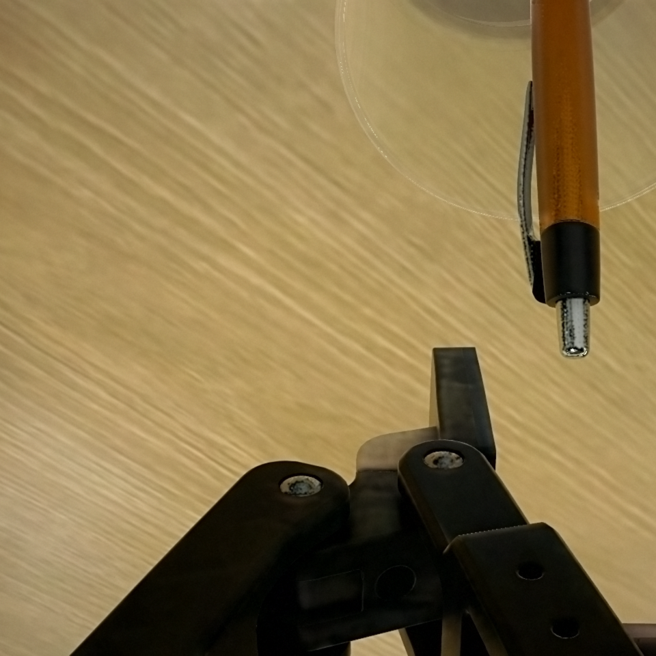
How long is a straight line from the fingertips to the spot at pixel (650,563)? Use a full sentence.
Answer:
The distance separating the spot at pixel (650,563) from the fingertips is 28.3 cm.
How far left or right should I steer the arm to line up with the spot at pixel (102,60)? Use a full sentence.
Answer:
The lateral move that lines the hand up with the spot at pixel (102,60) is 11.4 cm left.
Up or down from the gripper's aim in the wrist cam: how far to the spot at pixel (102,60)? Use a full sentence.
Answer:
Looking through the wrist camera, the vertical separation between the gripper's forward line and the spot at pixel (102,60) is 4.2 cm up.
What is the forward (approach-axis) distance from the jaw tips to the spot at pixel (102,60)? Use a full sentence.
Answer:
The forward offset of the spot at pixel (102,60) from the gripper's fingertips along the gripper's axis is 13.3 cm.
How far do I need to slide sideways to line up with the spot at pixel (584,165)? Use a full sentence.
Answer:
The off-center distance of the spot at pixel (584,165) from the gripper centerline is 0.6 cm right.
